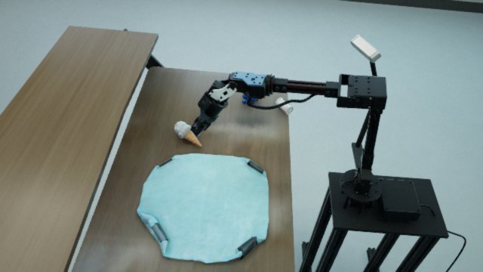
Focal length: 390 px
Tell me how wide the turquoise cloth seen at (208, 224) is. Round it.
approximately 31 centimeters

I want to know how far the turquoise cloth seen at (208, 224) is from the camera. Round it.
approximately 91 centimeters

